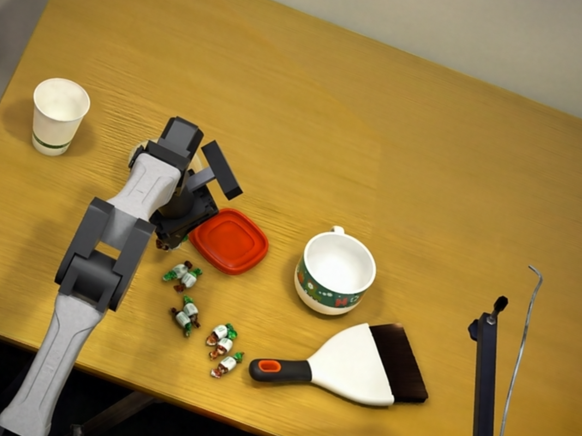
Let me check the distance from the white paper cup near (x=55, y=100) to the surface at (x=92, y=7). [feet] A rough figure will do.

Roughly 1 foot.

If I'm looking through this camera, how far away is the wrapped candy near (x=223, y=344)? [feet] A rough figure will do.

Roughly 9 feet.

Report the depth value at the surface at (x=238, y=314). [feet] A rough figure will do.

Roughly 9 feet.

